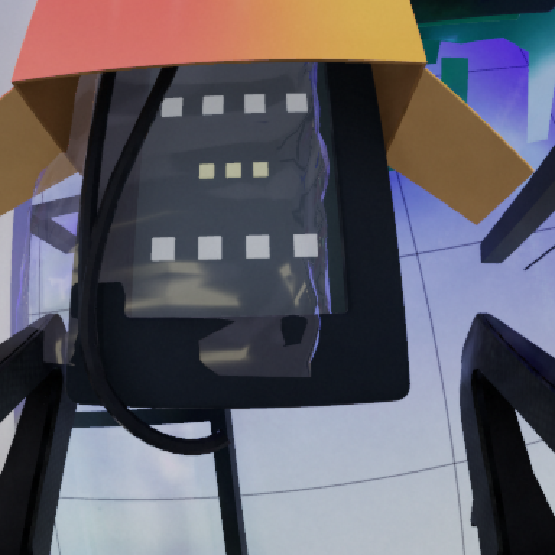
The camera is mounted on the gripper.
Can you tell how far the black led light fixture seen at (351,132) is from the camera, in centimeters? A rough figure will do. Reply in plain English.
Looking through the camera, the black led light fixture seen at (351,132) is about 10 cm away.
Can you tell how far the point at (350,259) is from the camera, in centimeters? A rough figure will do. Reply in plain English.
Looking through the camera, the point at (350,259) is about 9 cm away.
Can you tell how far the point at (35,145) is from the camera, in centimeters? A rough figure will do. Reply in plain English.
Looking through the camera, the point at (35,145) is about 9 cm away.
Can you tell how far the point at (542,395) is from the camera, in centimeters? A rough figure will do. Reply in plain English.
Looking through the camera, the point at (542,395) is about 7 cm away.
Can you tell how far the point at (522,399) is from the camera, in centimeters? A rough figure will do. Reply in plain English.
Looking through the camera, the point at (522,399) is about 7 cm away.
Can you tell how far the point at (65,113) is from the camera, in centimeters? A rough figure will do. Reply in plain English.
Looking through the camera, the point at (65,113) is about 10 cm away.
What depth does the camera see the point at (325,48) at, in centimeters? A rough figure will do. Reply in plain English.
The point at (325,48) appears at a camera distance of 7 cm.
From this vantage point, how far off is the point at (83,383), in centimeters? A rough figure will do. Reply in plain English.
From the lens, the point at (83,383) is about 9 cm away.
